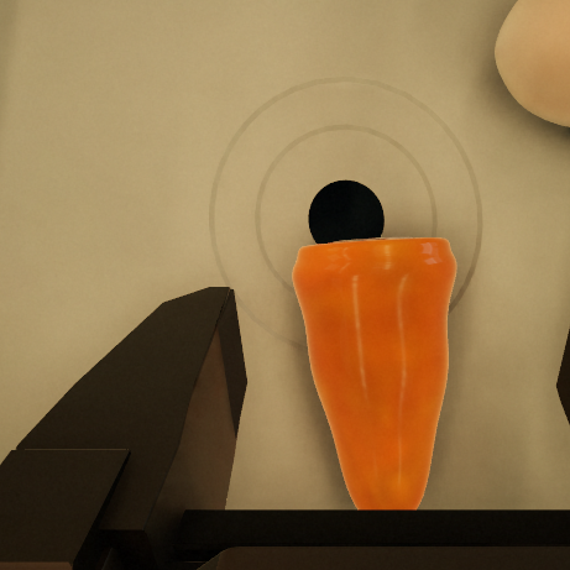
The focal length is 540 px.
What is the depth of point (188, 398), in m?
0.062
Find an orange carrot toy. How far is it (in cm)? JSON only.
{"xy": [401, 330], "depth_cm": 9.5}
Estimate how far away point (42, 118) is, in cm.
12.1
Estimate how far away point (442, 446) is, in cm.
12.3
